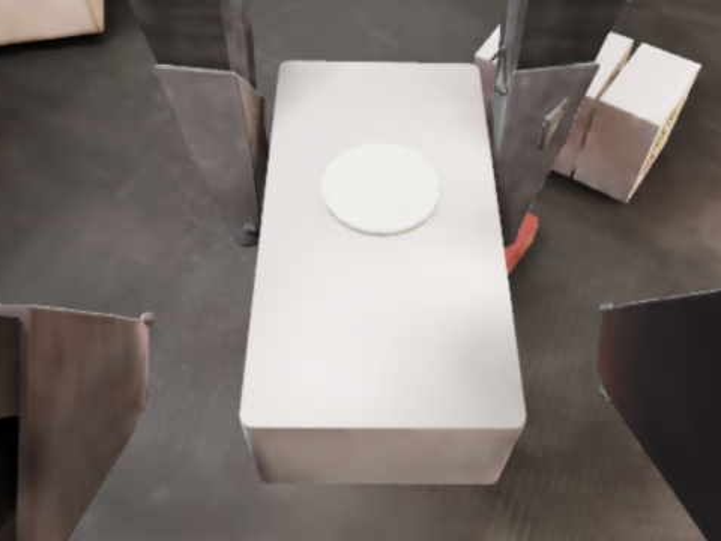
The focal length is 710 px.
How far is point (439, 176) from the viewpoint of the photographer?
0.109 m

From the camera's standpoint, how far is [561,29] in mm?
104

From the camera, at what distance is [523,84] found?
0.107 m

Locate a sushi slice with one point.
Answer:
(645, 102)

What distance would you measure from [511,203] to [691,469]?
54mm

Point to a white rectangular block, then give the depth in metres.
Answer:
(430, 334), 0.092 metres

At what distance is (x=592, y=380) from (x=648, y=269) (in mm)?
48

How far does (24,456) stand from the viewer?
0.213 feet

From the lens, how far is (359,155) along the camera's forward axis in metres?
0.109

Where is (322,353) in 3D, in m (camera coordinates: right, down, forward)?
(-0.005, 0.011, 0.091)

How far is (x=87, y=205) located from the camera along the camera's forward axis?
25.0 cm

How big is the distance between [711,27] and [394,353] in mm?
288

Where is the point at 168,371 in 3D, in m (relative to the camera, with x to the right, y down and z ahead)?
(-0.057, 0.030, 0.211)

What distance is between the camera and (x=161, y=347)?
0.709ft

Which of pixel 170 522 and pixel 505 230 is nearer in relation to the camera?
pixel 505 230

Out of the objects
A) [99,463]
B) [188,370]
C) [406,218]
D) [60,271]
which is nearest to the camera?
[99,463]

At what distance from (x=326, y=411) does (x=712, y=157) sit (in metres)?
0.229

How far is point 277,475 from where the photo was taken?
0.099 meters

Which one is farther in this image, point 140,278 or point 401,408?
point 140,278
